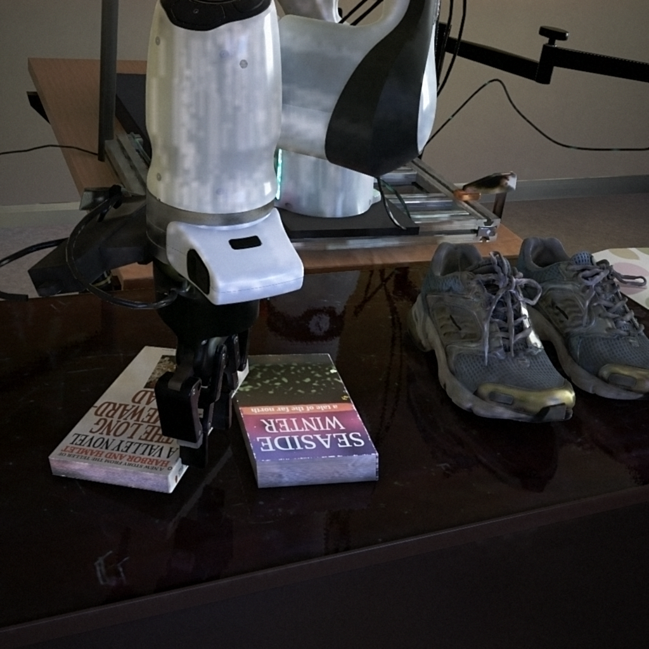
closest to cam between the spot at column 44, row 369 and the spot at column 88, row 151?
Answer:
the spot at column 44, row 369
closest to cam between the spot at column 172, row 410 and the thick book @ column 274, row 410?
Answer:
the spot at column 172, row 410
closest to cam between the spot at column 409, row 102 and the spot at column 511, row 313?
Answer:
the spot at column 409, row 102
closest to cam between the spot at column 617, row 509 and the spot at column 498, row 184?
Answer:
the spot at column 617, row 509
